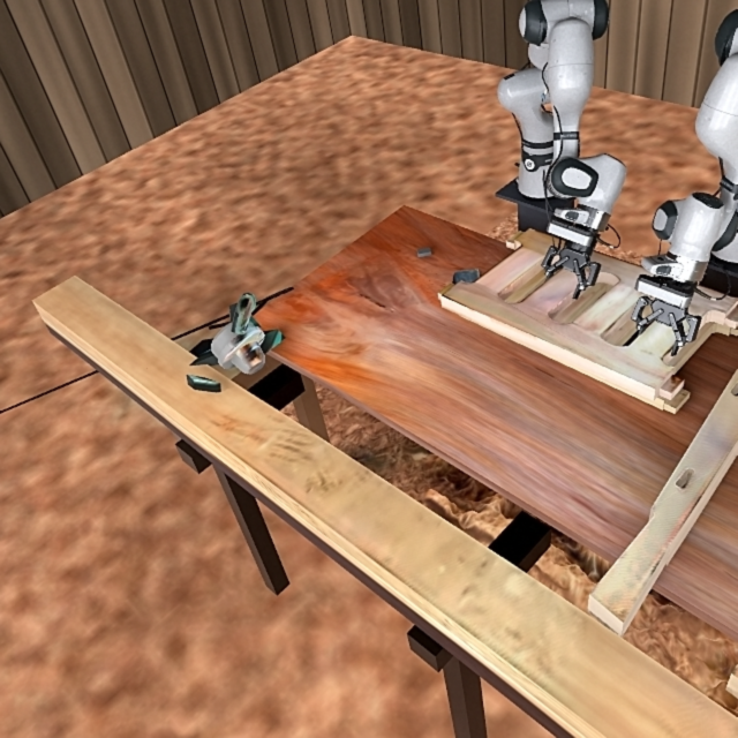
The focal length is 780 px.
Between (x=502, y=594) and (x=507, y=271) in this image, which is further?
(x=507, y=271)

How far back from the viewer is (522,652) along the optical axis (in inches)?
54.77

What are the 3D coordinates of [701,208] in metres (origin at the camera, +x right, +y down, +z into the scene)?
(0.700, -0.339, 1.635)

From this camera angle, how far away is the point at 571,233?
1899 millimetres

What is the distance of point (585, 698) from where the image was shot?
4.316 feet

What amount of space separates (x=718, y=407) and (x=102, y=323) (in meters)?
1.718

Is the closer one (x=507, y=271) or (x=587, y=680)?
(x=587, y=680)

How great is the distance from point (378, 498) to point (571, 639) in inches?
19.52

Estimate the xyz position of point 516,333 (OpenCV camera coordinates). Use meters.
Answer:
(0.360, -0.086, 1.899)

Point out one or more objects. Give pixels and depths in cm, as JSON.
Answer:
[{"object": "long wooden beam", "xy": [384, 525], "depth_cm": 163.8}]

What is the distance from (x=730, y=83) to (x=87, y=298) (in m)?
1.892

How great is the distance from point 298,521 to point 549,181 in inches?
41.38

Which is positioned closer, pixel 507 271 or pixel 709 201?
pixel 709 201

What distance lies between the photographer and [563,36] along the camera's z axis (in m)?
1.840

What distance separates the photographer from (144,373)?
2145mm

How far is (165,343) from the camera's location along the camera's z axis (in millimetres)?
2229

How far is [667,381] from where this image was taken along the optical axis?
1.704 m

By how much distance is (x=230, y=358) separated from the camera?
6.600 ft
